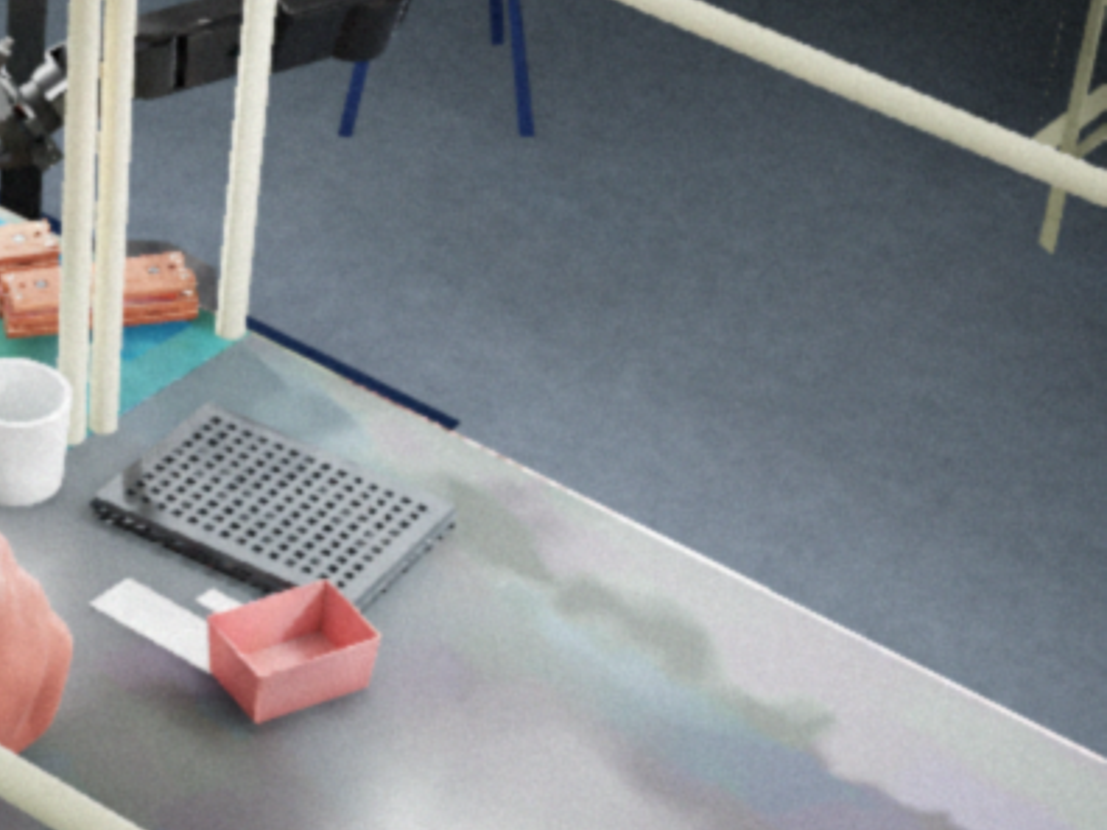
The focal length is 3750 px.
* **the small red bin span across:** 0.15 meters.
* **the small red bin depth value:** 3.45 meters.
